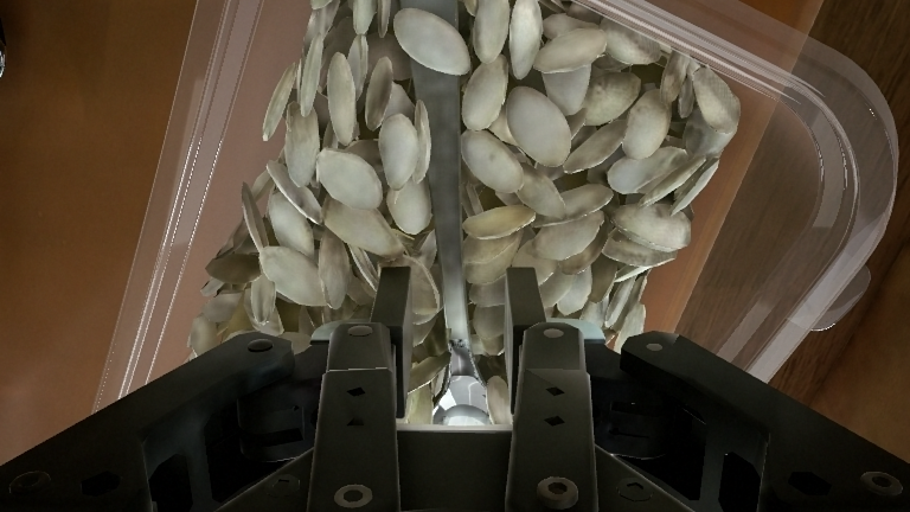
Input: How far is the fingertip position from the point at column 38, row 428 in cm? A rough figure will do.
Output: It measures 20 centimetres.
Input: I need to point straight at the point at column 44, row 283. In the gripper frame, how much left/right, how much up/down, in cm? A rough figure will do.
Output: You'd move 14 centimetres left and 2 centimetres down.
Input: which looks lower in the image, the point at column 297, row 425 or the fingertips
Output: The point at column 297, row 425 is lower in the image.
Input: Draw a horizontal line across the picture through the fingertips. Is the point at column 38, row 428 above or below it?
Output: The point at column 38, row 428 appears below the fingertips in the picture.
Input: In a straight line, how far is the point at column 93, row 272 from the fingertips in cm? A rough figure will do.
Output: My estimate: 14 centimetres.
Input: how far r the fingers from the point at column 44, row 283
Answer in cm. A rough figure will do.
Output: roughly 16 centimetres
